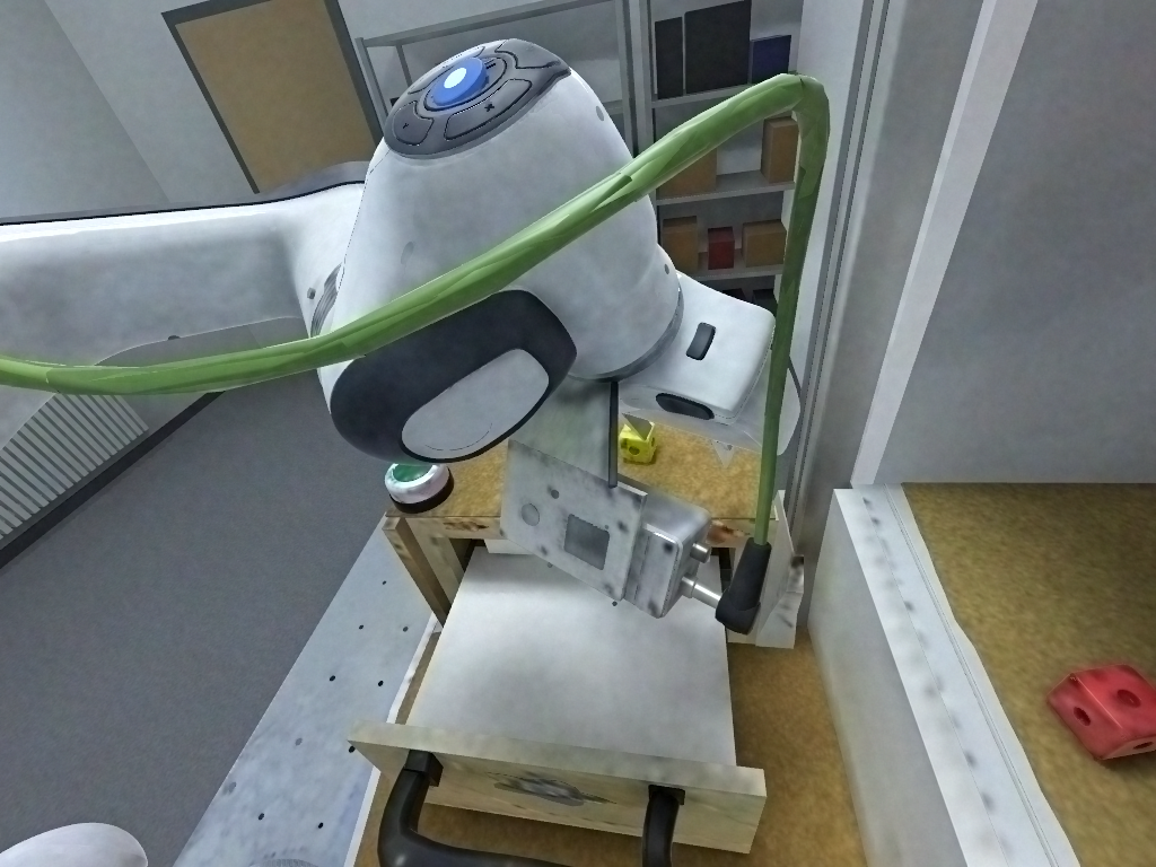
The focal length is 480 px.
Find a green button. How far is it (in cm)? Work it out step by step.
Position in the image: (412, 495)
Endpoints: (387, 488), (453, 488)
Size in pixels = 453 - 387 = 66 px
Actual size: about 6.8 cm
Depth = focal length * actual size / size in pixels = 480 * 6.8 / 66 = 49.5 cm
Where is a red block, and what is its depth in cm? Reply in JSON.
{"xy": [1087, 706], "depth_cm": 26.7}
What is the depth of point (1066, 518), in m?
0.386
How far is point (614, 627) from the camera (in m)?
0.509
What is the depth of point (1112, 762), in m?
0.269
